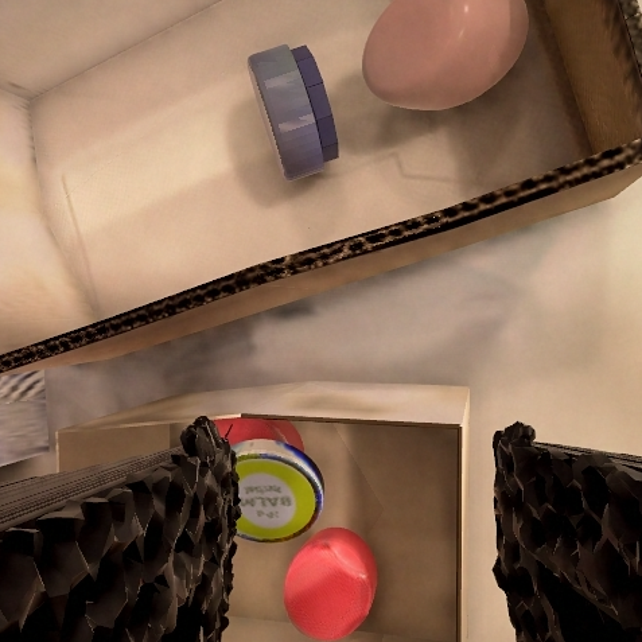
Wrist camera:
Prompt: Forward distance along the gripper's axis, fingertips to the blue round container at (286, 123)?
Response: About 9.7 cm.

Prompt: how far to point (261, 545) from the fingertips
Response: About 13.8 cm.

Prompt: Which way, and how far, should the hand shift sideways to be centered on the blue round container at (286, 123)?
Response: 1.4 cm to the left.

Prompt: How far sideways must you move the gripper to be aligned with point (455, 45)?
Response: 2.8 cm to the right.

Prompt: Tell me whether the hand should shift up or down, as the wrist camera sees it, to point at the blue round container at (286, 123).
Response: Up.

Prompt: How far away is point (107, 287) from the hand's fingertips?
Response: About 16.7 cm.

